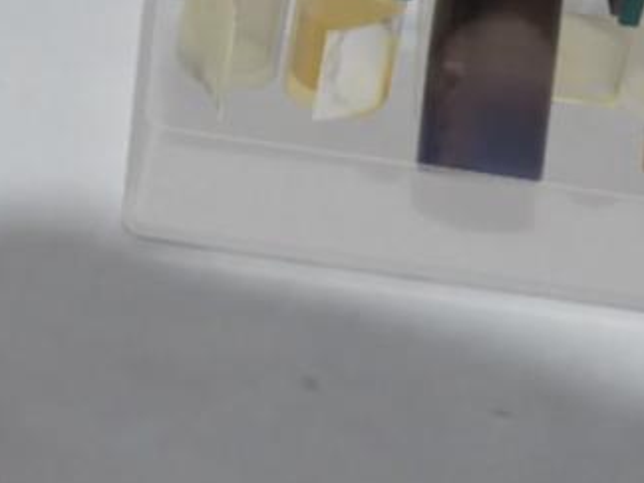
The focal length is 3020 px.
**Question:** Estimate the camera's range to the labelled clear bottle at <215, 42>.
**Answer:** 694 mm

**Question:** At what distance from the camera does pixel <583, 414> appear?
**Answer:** 610 mm

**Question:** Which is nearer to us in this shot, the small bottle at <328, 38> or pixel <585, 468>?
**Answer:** pixel <585, 468>

